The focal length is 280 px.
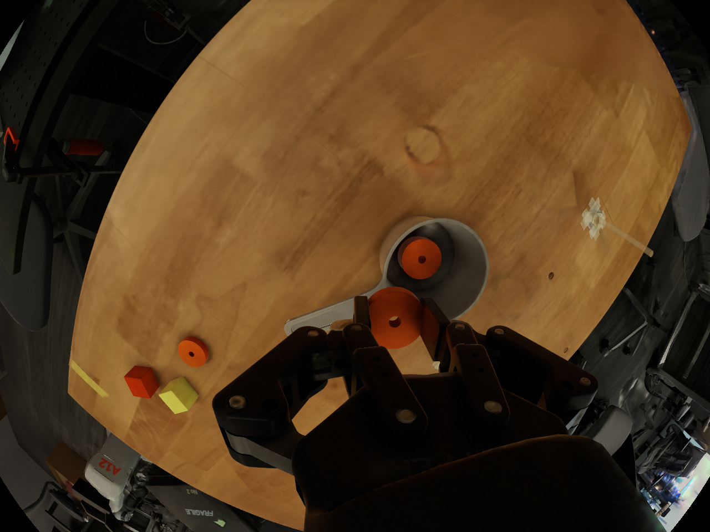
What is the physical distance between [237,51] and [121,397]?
0.49 m

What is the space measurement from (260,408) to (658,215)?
57.7 centimetres

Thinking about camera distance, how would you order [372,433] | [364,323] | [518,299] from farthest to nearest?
1. [518,299]
2. [364,323]
3. [372,433]

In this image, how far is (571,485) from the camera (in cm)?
2.3

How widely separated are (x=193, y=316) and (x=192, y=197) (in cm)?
12.6

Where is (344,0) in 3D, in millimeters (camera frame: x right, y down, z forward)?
(-10, -257, 190)

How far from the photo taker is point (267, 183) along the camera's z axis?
0.782ft

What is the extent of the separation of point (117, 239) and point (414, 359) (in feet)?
1.19

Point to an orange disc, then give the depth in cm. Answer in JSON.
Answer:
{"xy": [431, 249], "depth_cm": 23.9}

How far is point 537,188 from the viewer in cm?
25.2

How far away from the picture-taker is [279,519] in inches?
16.01

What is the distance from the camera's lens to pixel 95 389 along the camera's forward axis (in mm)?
298

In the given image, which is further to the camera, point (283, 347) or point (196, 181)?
point (196, 181)

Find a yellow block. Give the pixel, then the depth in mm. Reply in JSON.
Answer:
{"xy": [175, 396], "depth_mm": 267}

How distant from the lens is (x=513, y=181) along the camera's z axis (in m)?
0.25

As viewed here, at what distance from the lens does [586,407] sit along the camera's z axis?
7.2 centimetres

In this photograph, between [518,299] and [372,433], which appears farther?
[518,299]

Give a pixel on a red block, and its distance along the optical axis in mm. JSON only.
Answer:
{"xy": [145, 379], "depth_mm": 269}

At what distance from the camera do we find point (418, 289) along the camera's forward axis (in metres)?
0.27

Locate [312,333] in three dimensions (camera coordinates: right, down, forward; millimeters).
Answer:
(-17, 27, 113)
